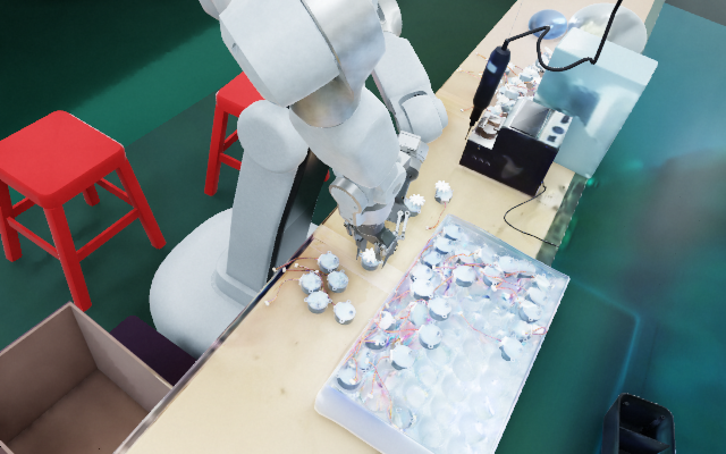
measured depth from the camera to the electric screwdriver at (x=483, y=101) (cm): 125.0
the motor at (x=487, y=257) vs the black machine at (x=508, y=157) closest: motor
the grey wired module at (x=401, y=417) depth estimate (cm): 82.6
